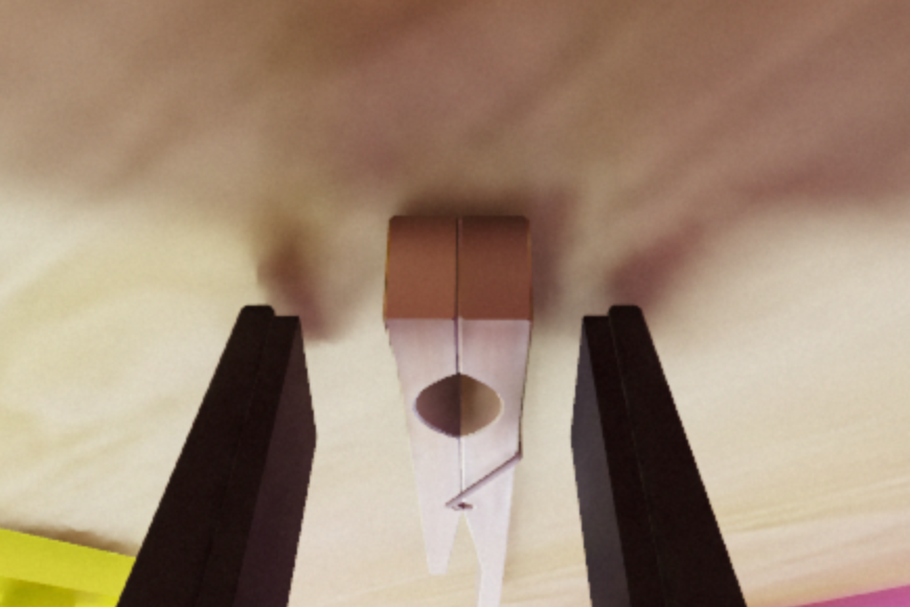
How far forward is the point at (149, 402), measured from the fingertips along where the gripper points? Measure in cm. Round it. 2 cm along the approach axis.
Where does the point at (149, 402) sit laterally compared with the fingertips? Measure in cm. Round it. Probably 5 cm left.
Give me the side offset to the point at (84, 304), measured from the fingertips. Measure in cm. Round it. Estimate: 5 cm left.
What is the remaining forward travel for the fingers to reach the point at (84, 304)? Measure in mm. Roughly 8 mm ahead of the tips.
